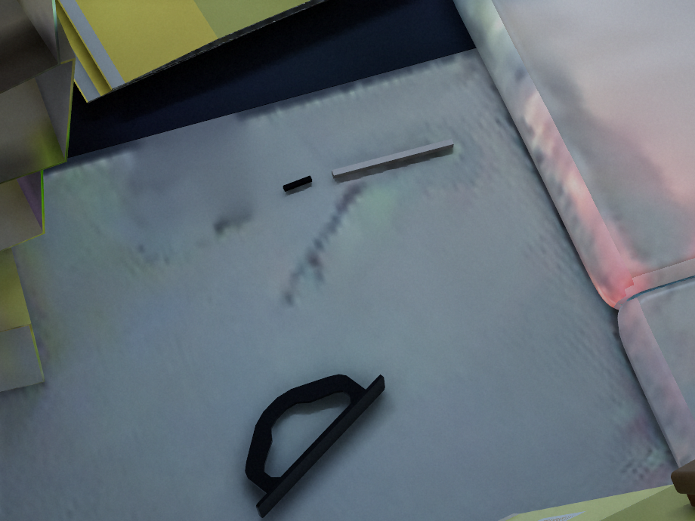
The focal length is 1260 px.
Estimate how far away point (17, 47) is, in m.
0.324
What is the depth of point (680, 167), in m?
0.452
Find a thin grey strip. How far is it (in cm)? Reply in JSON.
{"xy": [371, 162], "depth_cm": 47.2}
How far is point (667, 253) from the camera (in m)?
0.439
